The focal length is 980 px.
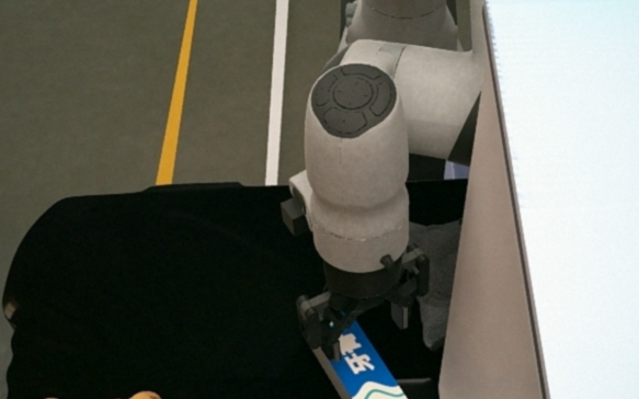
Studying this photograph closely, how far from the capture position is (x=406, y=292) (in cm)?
100.7

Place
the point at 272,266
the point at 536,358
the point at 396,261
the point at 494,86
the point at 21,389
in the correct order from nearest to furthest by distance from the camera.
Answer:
the point at 536,358 < the point at 494,86 < the point at 396,261 < the point at 21,389 < the point at 272,266

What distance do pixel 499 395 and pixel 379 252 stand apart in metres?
0.25

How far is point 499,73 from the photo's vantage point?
1.908 feet

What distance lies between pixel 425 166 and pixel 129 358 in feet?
1.77

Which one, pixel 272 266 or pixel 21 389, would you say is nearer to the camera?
pixel 21 389

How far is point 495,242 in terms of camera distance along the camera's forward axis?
25.24 inches

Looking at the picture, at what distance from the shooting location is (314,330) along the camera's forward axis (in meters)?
0.95

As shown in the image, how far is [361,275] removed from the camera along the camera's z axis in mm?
894

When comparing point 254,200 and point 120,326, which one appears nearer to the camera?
point 120,326

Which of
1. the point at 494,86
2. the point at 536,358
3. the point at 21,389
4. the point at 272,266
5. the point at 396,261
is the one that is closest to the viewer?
the point at 536,358

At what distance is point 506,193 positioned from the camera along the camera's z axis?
1.956 feet

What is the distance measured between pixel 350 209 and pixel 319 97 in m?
0.10

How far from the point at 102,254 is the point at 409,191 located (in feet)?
1.30

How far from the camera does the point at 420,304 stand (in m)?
1.12

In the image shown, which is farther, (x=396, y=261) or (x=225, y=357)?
(x=225, y=357)

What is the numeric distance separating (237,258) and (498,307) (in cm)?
61.4

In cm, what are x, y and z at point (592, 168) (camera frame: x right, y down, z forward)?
(14.8, -1.7, 53.5)

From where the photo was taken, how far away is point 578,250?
1.644 feet

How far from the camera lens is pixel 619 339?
468 mm

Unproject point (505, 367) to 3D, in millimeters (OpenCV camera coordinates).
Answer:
(116, 105, 611)

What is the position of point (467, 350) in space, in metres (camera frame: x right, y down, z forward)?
(0.120, 0.122, 0.795)

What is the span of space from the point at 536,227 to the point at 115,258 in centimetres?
79.6
